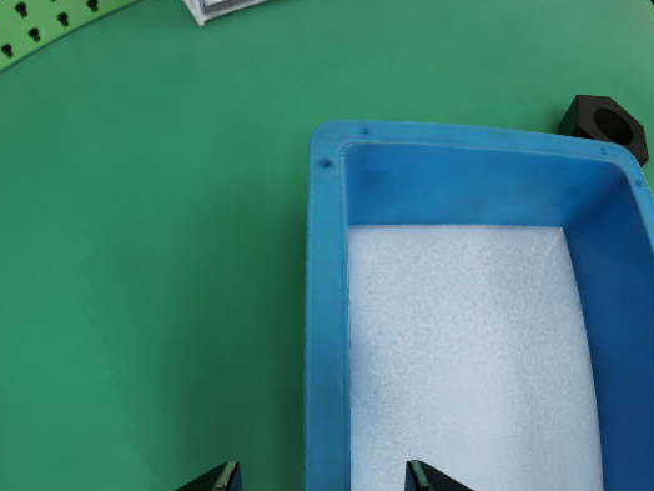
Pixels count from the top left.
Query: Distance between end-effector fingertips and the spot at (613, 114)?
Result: Approx. 430 mm.
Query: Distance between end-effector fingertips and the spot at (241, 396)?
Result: Approx. 129 mm.
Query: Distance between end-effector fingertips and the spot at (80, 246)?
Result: Approx. 296 mm.
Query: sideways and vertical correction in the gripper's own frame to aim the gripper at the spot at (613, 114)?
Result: Right by 298 mm; up by 250 mm.
